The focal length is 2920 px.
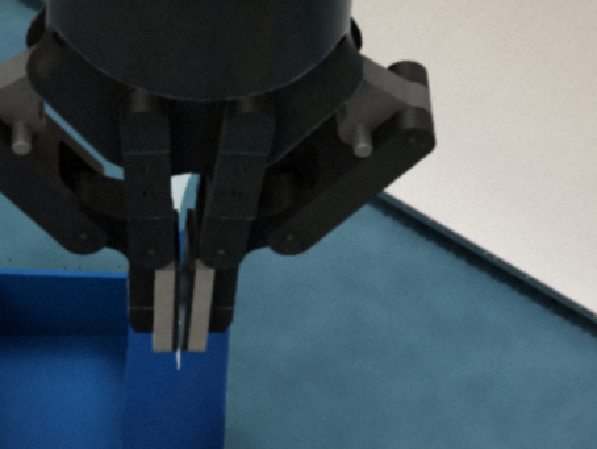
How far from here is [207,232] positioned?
769mm

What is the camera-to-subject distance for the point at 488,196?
0.983 meters

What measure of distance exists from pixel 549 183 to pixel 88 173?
25.4 centimetres

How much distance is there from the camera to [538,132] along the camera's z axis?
3.290 ft

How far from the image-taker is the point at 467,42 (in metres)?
1.028

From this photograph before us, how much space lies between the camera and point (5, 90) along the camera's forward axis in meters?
0.735

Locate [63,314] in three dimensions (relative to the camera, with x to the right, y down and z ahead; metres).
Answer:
(-0.075, 0.028, 0.933)

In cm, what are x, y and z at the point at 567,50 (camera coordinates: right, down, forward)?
(9.5, -6.1, 102.9)

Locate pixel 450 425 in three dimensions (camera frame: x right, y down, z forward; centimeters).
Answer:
(4.8, 6.4, 93.1)

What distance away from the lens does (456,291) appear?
968mm

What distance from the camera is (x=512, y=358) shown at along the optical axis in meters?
0.951

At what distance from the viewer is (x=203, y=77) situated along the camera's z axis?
689mm

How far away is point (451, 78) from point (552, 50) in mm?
39

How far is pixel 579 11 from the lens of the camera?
1.042 metres
